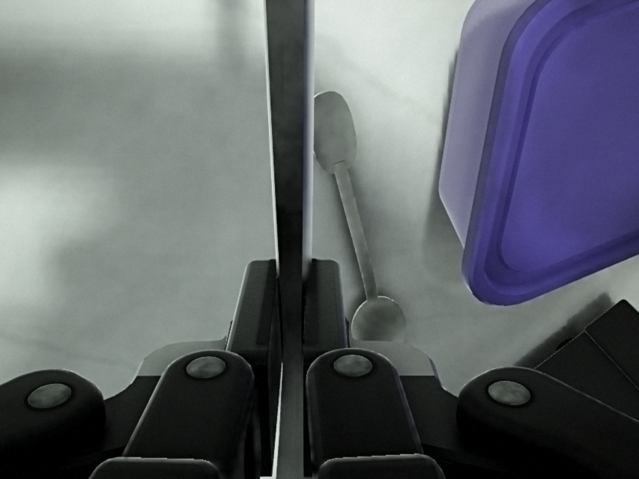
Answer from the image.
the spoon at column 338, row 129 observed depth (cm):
32.9
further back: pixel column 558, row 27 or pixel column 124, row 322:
pixel column 124, row 322
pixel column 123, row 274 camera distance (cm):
34.1
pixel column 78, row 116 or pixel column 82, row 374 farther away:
pixel column 82, row 374
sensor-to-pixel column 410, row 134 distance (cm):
34.7
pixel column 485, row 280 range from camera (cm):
32.2
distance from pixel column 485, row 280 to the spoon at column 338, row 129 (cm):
10.4
